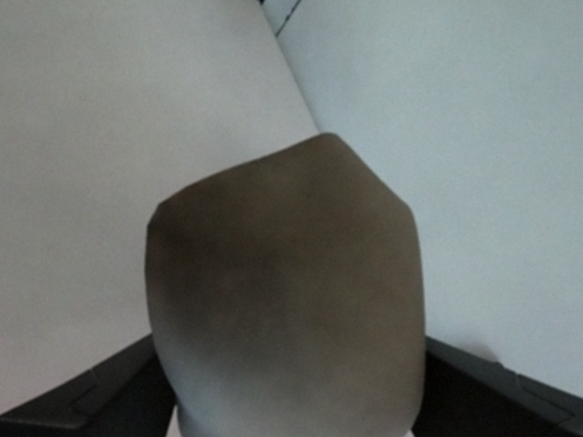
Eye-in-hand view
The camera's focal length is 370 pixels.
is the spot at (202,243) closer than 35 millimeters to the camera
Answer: no
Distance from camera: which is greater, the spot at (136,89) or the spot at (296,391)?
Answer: spot at (136,89)
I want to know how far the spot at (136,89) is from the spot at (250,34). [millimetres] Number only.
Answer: 116
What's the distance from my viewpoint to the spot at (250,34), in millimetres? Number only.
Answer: 309
